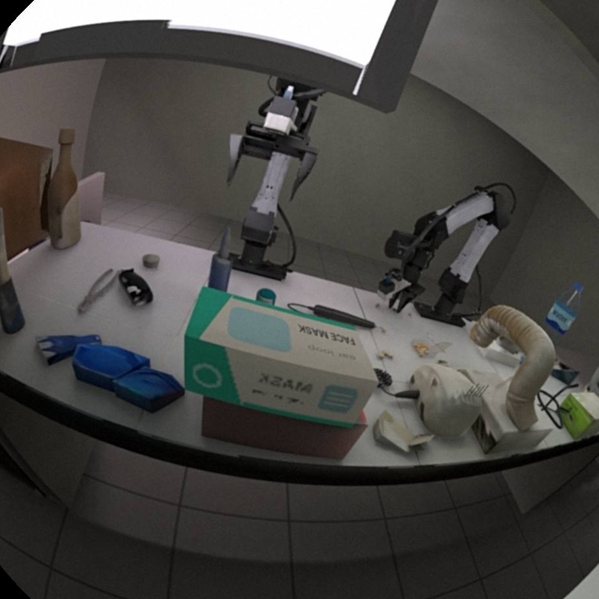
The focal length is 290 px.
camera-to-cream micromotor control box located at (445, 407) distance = 40.5 centimetres
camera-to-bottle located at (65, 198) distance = 51.4 centimetres
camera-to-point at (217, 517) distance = 79.2 centimetres
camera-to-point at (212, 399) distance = 29.0 centimetres
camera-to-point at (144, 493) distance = 77.2 centimetres
